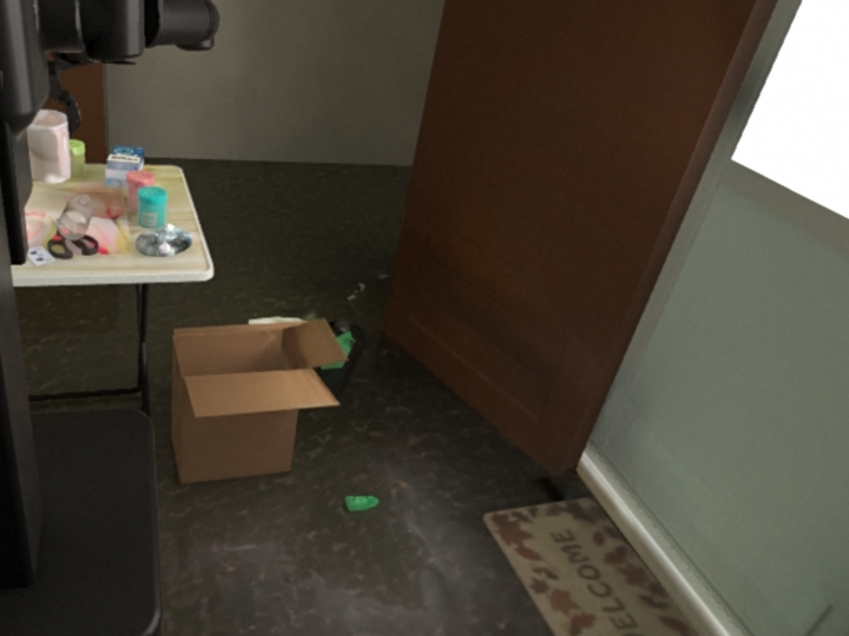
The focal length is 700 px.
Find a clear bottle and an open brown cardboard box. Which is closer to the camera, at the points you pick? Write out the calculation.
Clear bottle: at (71, 221), depth ≈ 143.1 cm
Open brown cardboard box: at (235, 378), depth ≈ 173.0 cm
Depths: 143.1 < 173.0
Closer to the camera: clear bottle
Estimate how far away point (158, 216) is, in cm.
156.5
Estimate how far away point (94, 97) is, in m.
3.291
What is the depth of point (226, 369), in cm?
195.7
